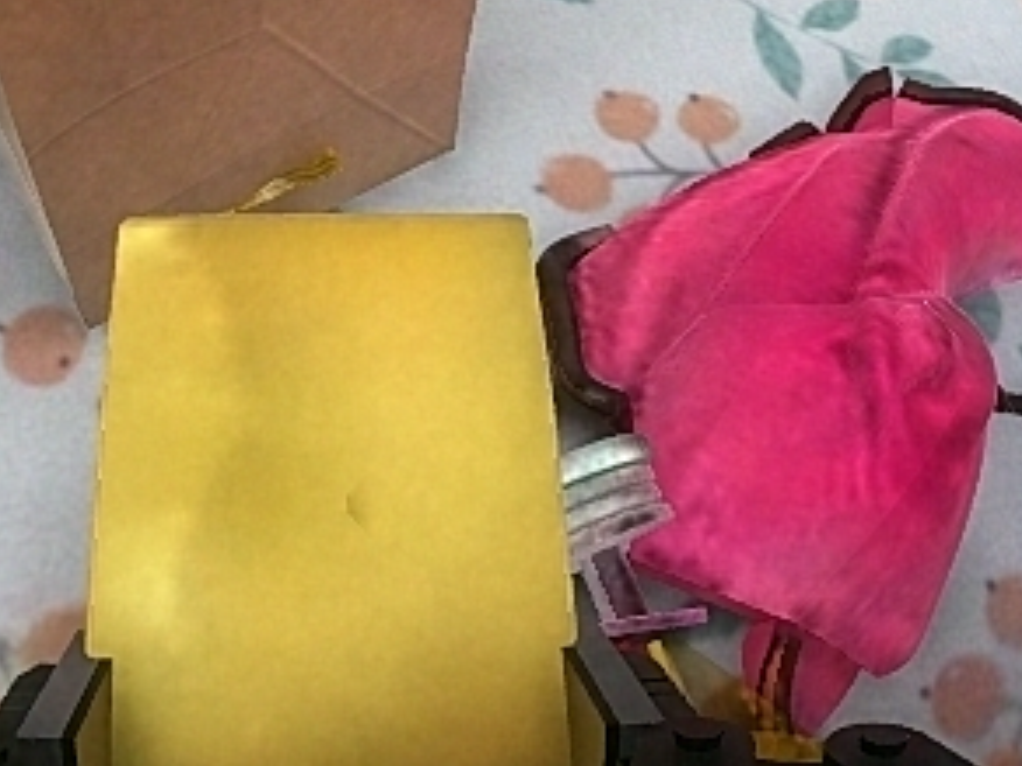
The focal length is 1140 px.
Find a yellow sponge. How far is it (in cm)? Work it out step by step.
Location: (341, 484)
Opposite edges: (91, 564), (570, 564)
Apparent size = 570 − 91 = 479 px
Physical size ≈ 6.1 cm
Depth = focal length × physical size ÷ apparent size = 1140 × 6.1 ÷ 479 = 14.5 cm
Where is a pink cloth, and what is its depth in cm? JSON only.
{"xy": [778, 320], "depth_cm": 24.1}
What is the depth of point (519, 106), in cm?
31.1
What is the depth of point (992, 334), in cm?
28.4
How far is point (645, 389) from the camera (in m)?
0.247
